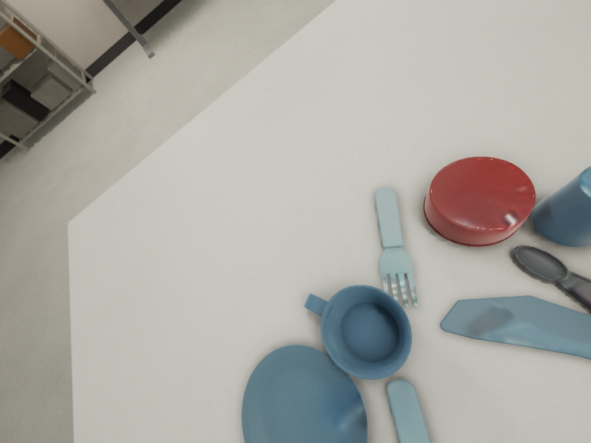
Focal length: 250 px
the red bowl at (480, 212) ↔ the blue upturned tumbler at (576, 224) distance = 5.0 centimetres
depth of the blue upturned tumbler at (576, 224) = 17.2 centimetres
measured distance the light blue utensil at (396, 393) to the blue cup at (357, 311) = 6.0 centimetres
